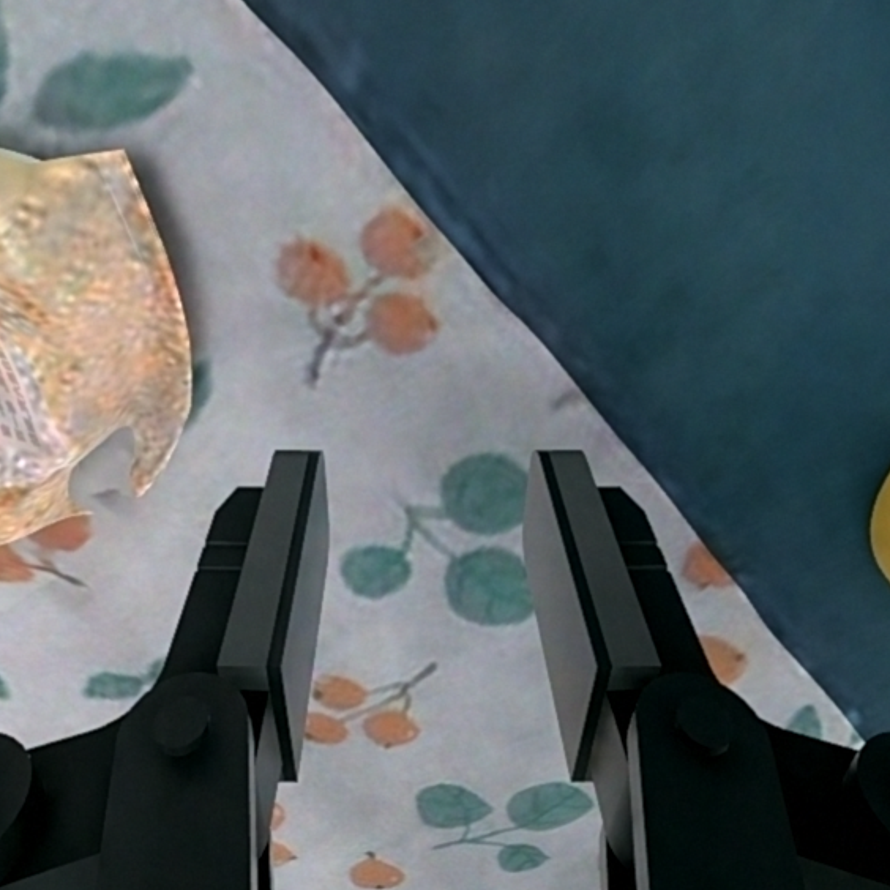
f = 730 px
Operator: How far should you strafe to line up with pixel x=437, y=284? Use cm. Format: JSON Count right as positive.
Robot: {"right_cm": 0.5}
Operator: What's the spacing between the jaw tips and pixel x=305, y=366? Use cm. Format: JSON
Robot: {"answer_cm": 10.4}
Operator: How far in front of the tool tip does pixel x=437, y=284 sit along the gripper's axis, ignoring sideways offset? Use cm. Format: JSON
Robot: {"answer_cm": 9.1}
